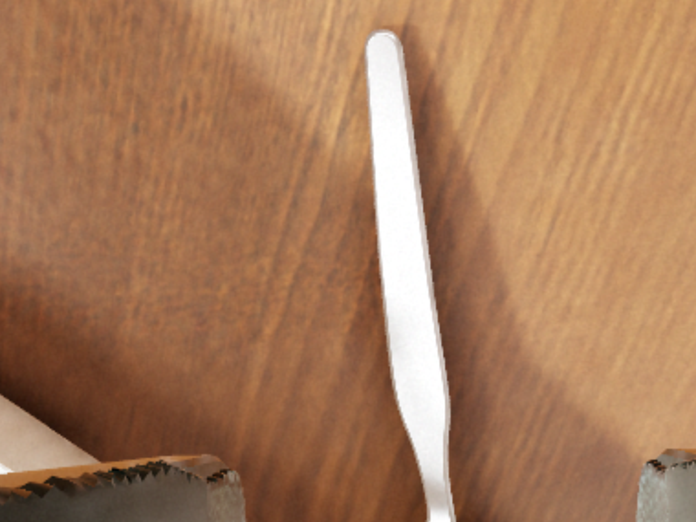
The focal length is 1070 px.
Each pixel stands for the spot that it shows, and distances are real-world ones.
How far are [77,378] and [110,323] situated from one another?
0.015 meters

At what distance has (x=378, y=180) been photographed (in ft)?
0.602

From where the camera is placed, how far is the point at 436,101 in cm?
18.2

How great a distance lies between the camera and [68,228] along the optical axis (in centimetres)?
19.2

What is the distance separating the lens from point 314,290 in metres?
0.201

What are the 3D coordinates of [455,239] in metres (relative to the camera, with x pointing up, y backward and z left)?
(0.004, -0.196, -0.020)

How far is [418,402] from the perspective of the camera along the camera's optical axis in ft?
0.652

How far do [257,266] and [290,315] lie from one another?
0.48 inches

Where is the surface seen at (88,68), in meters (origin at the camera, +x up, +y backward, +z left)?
(0.030, -0.178, 0.041)

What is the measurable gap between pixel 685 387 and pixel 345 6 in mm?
106

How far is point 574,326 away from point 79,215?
94mm

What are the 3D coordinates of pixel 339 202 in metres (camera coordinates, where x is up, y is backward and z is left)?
(0.010, -0.191, 0.001)

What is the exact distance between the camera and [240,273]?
198 millimetres

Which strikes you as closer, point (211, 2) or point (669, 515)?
point (669, 515)

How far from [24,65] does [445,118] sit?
0.223 ft

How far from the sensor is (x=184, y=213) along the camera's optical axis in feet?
0.628

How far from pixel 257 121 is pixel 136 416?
0.221 feet

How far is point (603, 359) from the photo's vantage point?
212 mm

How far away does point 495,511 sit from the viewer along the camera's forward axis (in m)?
0.232
